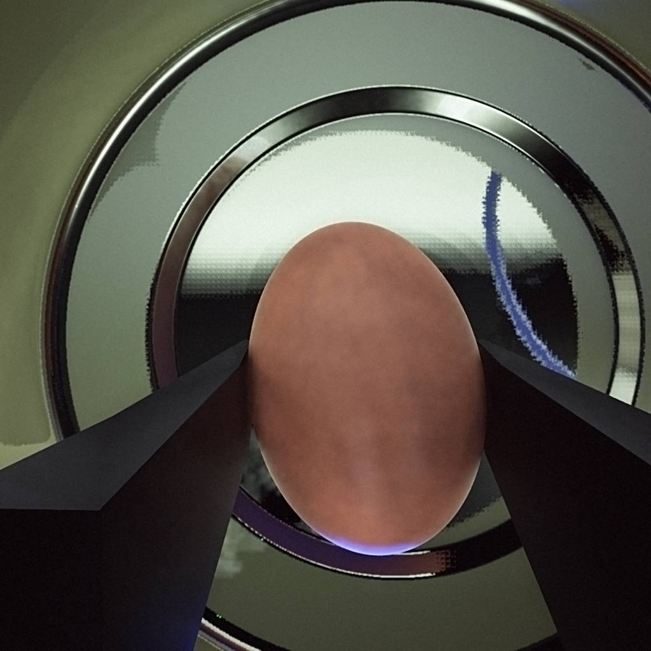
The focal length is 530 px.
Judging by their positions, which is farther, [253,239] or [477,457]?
[253,239]

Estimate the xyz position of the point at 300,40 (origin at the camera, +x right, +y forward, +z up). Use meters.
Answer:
(-0.007, 0.150, 0.081)

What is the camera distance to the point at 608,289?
0.491 ft

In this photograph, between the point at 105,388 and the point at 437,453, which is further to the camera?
the point at 105,388

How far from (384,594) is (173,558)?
9.9cm

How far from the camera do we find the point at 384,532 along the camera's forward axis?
3.27 inches

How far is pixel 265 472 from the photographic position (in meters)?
0.149

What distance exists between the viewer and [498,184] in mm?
151

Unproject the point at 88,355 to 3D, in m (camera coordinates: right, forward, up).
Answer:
(-0.067, 0.148, -0.008)

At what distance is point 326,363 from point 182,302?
0.086 m

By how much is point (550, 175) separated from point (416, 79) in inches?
1.86

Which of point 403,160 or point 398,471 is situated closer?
point 398,471

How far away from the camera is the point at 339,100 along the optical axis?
0.492 ft

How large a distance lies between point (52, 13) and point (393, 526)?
0.123m

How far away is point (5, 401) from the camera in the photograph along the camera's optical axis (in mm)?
130

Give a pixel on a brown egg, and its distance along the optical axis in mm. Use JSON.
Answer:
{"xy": [390, 473], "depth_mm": 78}

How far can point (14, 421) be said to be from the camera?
131 millimetres

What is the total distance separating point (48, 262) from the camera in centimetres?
14.5
